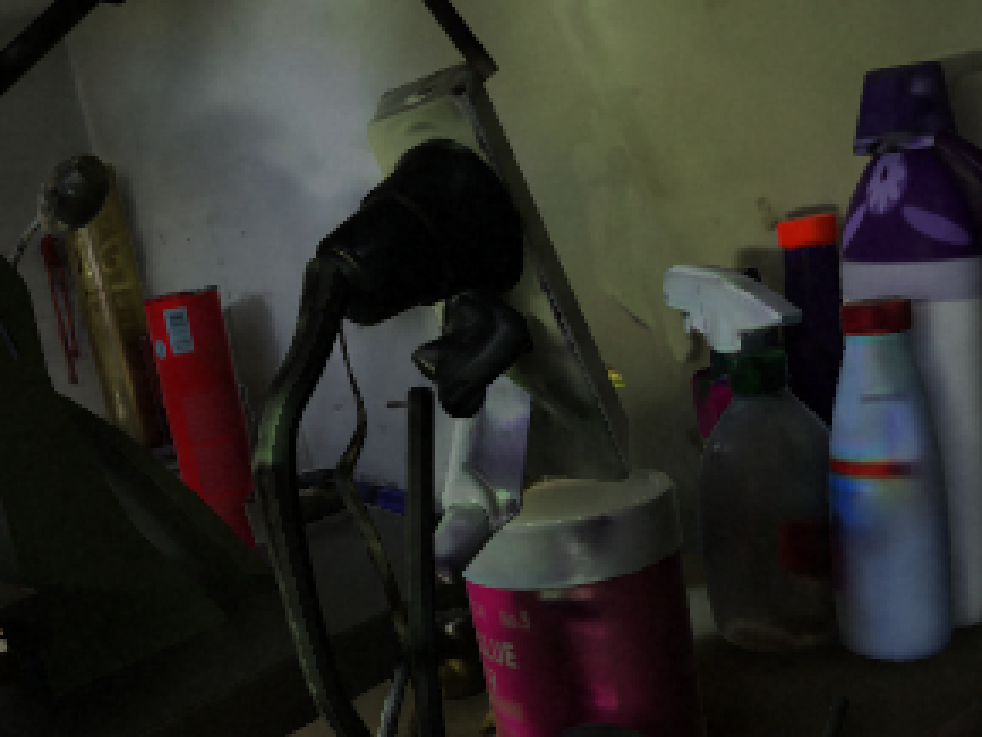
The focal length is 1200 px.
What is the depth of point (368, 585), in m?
0.785
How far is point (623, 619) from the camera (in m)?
0.486
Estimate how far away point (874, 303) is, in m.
0.567
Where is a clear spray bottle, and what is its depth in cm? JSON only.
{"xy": [752, 572], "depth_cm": 61.9}
